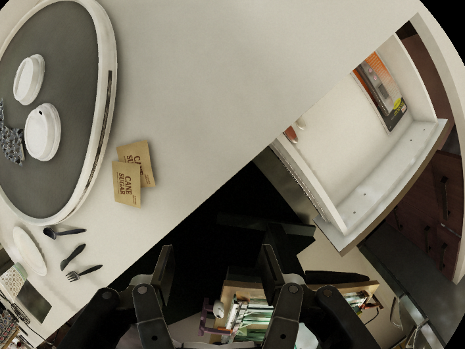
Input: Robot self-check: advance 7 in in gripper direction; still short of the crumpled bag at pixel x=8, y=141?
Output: No.
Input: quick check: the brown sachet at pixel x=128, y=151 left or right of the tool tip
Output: Left!
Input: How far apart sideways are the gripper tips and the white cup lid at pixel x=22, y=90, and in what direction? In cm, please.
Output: Estimate: 32.1 cm left.
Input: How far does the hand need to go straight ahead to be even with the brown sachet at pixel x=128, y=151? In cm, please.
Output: That'd be 12.4 cm.
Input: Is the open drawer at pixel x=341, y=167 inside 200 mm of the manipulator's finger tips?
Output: No.
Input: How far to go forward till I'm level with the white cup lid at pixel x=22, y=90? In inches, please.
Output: 4.4 in or so.
